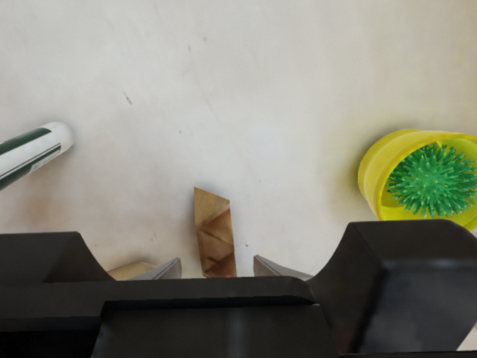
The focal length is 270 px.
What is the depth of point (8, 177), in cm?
10.5
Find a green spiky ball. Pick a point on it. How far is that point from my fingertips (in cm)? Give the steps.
Where the fingertips would meet: pixel (217, 262), depth ≈ 15.3 cm
Green spiky ball: pixel (450, 181), depth ≈ 12.6 cm
Forward = object depth − fingertip depth = 12.6 − 15.3 = -2.7 cm
Right of the fingertips ≈ 10.9 cm
Down from the fingertips ≈ -5.0 cm
Total distance = √(forward² + right² + down²) = √((-2.7)² + 10.9² + (-5.0)²) = 12.3 cm
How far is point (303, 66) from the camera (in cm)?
14.3
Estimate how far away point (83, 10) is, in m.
0.14
